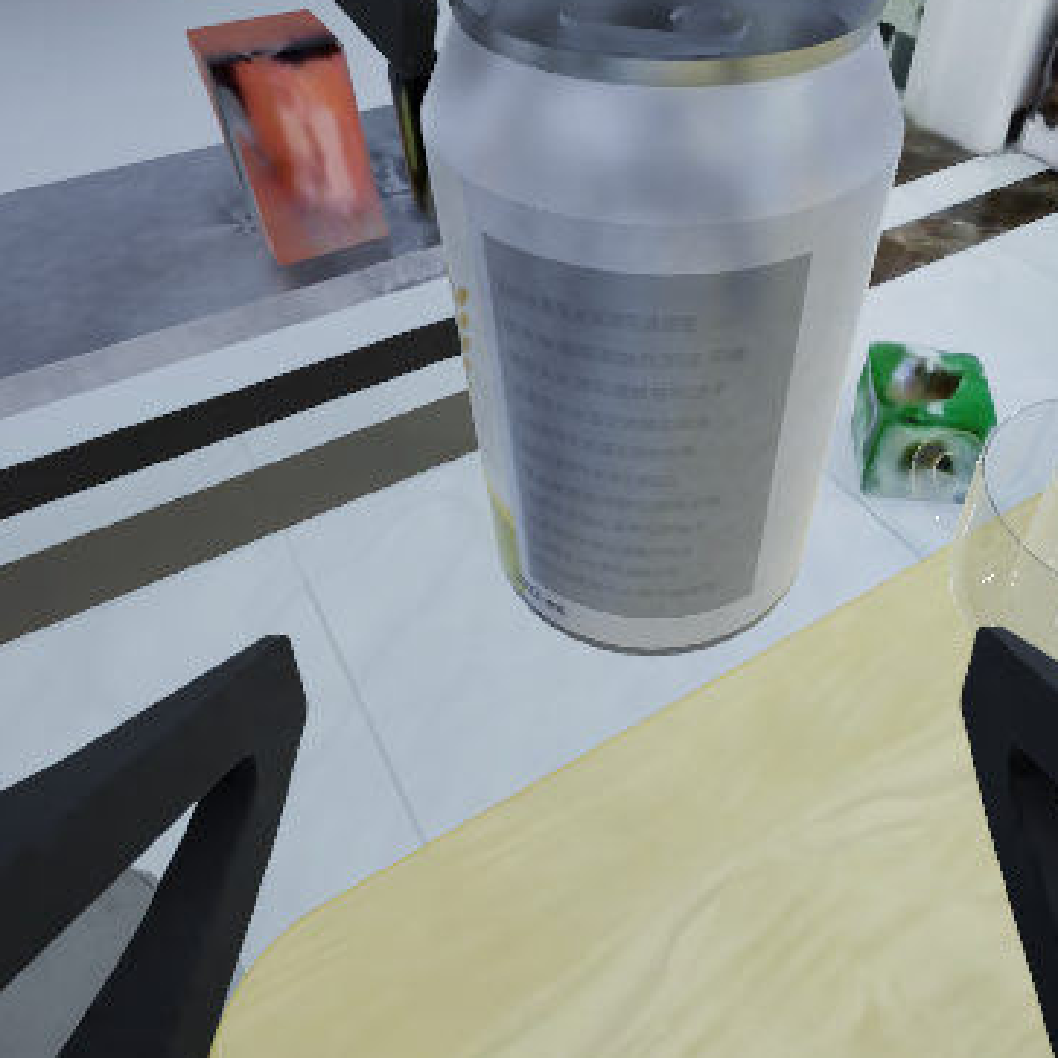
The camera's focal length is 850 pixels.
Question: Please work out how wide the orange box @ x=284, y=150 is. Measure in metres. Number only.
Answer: 0.135

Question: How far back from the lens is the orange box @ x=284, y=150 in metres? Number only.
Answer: 0.829

